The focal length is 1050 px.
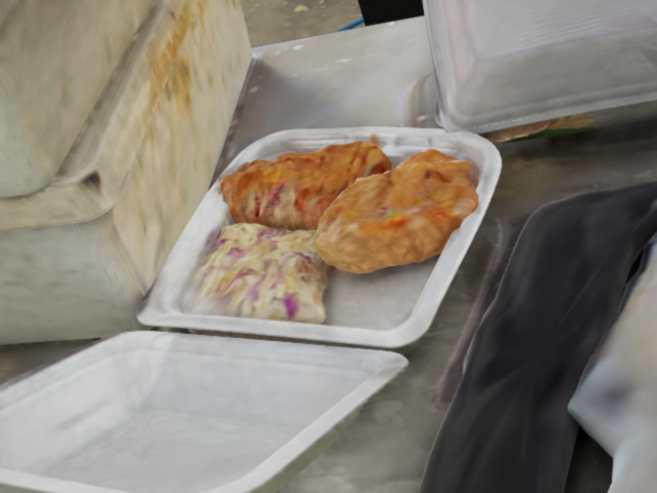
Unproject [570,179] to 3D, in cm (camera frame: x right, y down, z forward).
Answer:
(15.8, -4.4, 68.2)

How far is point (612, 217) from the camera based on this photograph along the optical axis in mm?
607

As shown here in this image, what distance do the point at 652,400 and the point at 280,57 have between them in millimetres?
519

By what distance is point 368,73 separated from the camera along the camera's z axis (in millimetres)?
849

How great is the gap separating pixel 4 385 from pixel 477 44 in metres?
0.345

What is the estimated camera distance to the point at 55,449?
21.63 inches

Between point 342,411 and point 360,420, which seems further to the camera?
point 360,420

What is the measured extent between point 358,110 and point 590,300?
308 millimetres

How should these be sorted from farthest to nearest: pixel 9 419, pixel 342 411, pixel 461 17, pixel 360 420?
pixel 461 17, pixel 360 420, pixel 9 419, pixel 342 411

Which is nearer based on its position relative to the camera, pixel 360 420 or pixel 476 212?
pixel 360 420

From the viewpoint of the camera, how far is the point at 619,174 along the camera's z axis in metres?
0.672

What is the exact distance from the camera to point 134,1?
2.260ft

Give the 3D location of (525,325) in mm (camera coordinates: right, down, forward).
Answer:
(105, 42, 561)

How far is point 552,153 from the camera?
70.7cm

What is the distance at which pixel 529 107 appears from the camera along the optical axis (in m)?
0.668

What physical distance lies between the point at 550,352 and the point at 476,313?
0.265 ft

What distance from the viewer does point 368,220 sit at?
2.041 ft

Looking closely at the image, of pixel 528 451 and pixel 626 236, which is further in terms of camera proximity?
pixel 626 236

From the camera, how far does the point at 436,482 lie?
508 millimetres

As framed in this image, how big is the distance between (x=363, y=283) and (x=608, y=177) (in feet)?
0.565

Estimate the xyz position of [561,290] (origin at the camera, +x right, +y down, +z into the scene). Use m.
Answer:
(0.127, 0.024, 0.574)

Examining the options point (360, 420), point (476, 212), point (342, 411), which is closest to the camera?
point (342, 411)

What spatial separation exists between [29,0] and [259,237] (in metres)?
0.213
